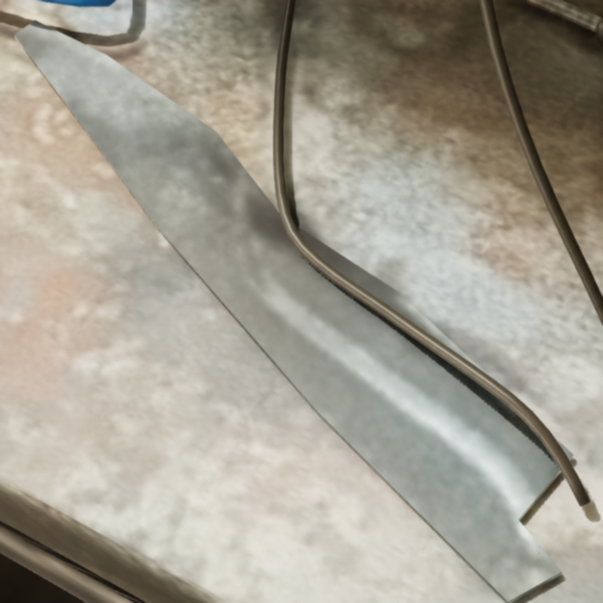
The thin dark cord at (575, 489) appears at a camera distance of 0.376 meters.
Straight-line distance, point (445, 239) to point (334, 262): 0.030 meters.
Taking depth into account, point (582, 213) and the thin dark cord at (575, 489) are 0.081 meters apart.
The z-distance from the camera to point (586, 250) is 0.416 meters.
Point (445, 239) appears at a camera distance of 0.419 meters.
